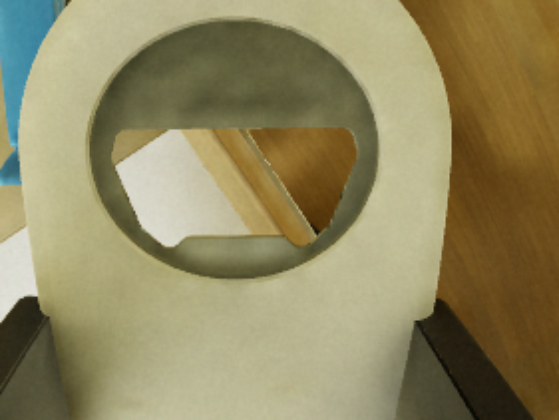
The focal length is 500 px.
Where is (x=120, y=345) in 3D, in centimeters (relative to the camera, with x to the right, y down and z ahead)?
(-1.9, 1.7, 5.8)

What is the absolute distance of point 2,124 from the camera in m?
0.101

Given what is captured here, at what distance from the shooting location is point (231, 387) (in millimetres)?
61

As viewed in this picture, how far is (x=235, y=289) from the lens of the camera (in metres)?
0.056

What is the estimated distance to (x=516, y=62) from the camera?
1008 mm

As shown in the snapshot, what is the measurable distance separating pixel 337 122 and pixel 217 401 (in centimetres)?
3.8

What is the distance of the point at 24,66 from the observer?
8.9cm

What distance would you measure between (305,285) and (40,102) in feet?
0.116

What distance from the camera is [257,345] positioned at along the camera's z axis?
0.194 feet

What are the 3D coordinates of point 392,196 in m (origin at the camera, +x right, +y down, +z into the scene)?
(0.012, -0.001, 0.054)

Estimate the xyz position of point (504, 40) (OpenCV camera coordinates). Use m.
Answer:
(0.502, -0.354, 0.990)

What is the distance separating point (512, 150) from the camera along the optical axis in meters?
1.070

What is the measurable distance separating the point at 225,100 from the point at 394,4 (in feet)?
0.067

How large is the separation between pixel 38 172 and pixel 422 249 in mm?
44

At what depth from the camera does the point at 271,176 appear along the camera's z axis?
306 mm

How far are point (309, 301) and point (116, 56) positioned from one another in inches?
1.35

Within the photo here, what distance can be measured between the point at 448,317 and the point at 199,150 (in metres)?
0.156

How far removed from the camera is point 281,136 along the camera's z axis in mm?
1013
